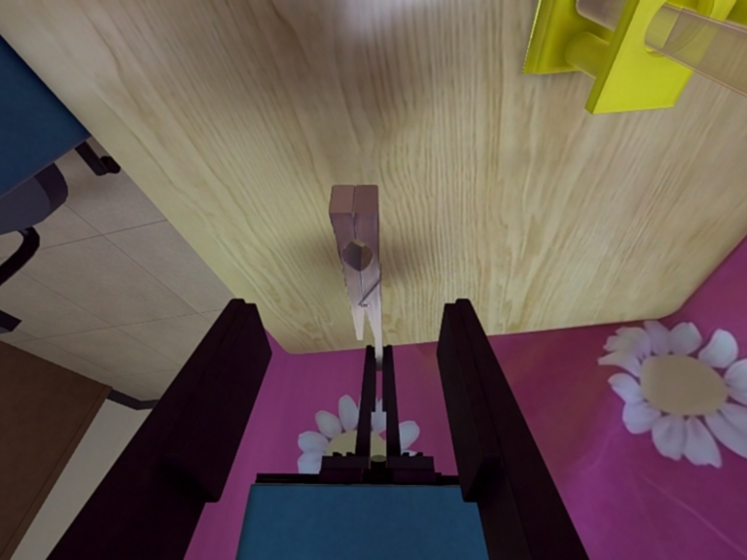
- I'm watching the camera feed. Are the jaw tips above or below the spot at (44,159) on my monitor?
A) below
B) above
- A) below
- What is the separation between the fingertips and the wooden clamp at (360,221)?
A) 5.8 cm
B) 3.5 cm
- B) 3.5 cm
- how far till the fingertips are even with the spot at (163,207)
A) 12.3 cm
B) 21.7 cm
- B) 21.7 cm
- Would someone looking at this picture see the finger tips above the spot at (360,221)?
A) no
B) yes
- A) no
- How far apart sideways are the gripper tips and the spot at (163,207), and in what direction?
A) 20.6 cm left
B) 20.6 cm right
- A) 20.6 cm left
